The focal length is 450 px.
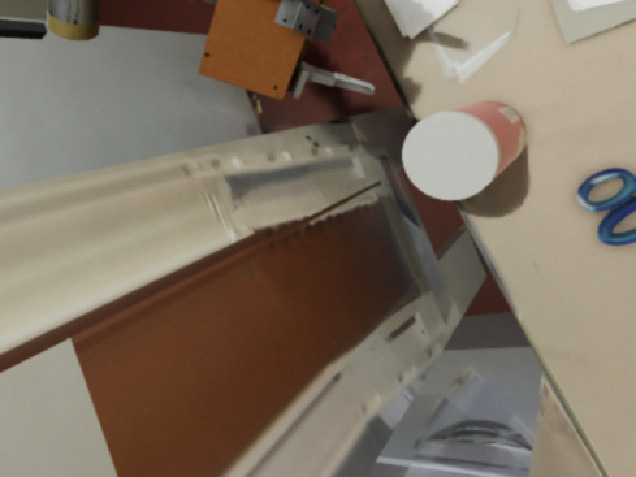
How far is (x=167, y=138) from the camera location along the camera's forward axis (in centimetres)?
121.6

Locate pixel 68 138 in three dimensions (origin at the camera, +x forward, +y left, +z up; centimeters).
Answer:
(96.4, 61.1, 24.7)

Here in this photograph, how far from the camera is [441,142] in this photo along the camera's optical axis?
42.3cm

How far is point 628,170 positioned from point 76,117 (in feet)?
3.443

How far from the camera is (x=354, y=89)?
41.9 centimetres

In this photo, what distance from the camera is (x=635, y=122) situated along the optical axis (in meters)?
0.494

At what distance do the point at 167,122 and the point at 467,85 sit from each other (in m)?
0.937

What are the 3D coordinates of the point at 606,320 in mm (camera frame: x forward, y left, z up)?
(570, -293, -75)

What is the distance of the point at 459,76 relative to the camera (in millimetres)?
547

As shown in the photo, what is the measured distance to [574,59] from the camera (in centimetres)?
49.5

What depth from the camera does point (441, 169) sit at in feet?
1.415

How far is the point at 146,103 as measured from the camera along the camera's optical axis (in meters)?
1.177

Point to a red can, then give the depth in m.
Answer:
(454, 135), 0.416 m
